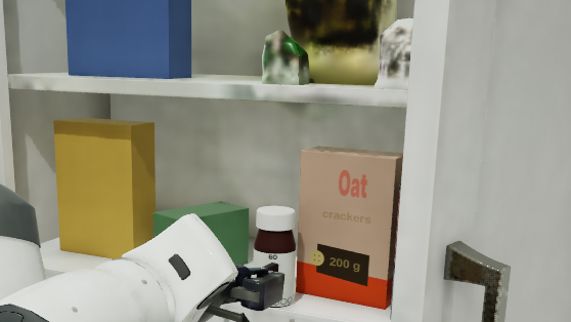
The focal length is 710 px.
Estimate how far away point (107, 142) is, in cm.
97.4
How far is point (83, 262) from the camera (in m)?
1.001
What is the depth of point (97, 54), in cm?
94.9
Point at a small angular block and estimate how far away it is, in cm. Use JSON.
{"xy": [293, 68], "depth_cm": 80.7}
